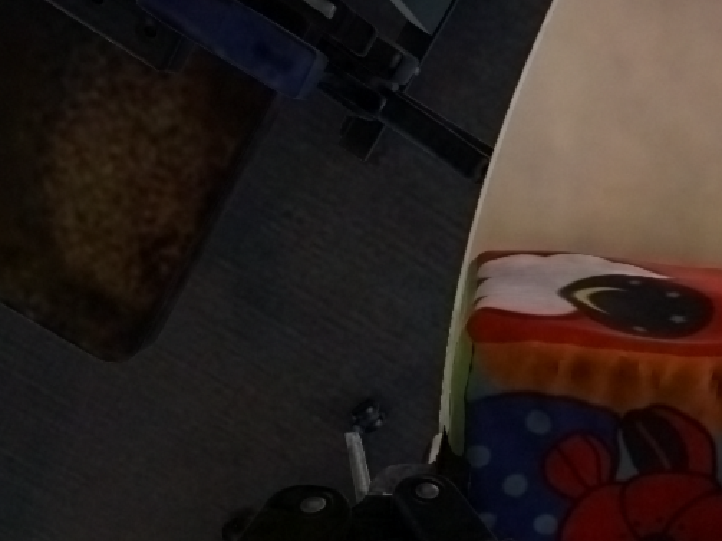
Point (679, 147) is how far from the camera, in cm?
~22.1 cm.

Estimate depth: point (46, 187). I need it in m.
~0.354 m.

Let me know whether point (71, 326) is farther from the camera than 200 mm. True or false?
True.

